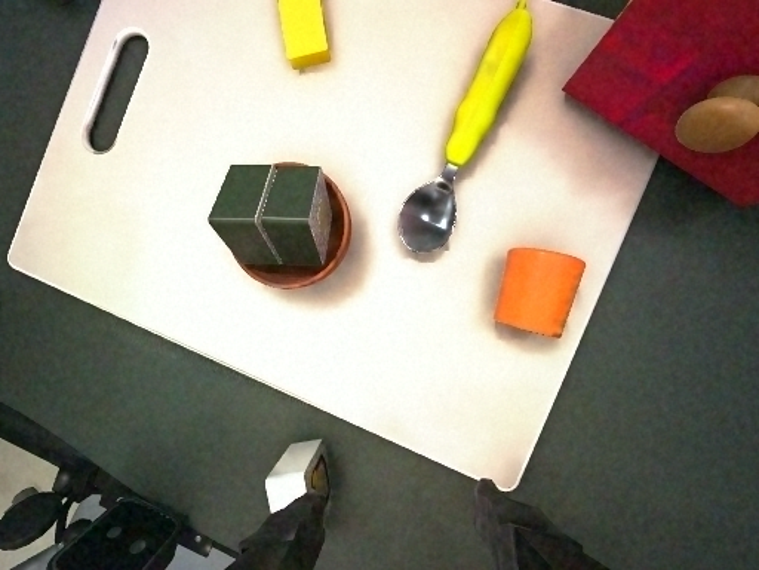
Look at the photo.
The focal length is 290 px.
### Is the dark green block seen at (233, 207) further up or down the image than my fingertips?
up

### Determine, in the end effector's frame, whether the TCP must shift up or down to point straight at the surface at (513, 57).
up

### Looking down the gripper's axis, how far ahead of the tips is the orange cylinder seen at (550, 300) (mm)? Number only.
26

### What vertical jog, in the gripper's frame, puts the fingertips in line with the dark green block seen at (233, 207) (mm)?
up by 113

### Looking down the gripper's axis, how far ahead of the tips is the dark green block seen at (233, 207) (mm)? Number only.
15

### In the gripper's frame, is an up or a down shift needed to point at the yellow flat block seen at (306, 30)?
up

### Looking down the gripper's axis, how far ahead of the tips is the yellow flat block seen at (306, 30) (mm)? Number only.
56

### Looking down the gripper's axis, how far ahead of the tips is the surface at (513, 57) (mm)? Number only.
37

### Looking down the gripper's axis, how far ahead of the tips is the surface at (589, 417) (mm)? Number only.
65

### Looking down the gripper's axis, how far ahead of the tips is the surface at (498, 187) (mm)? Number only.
58

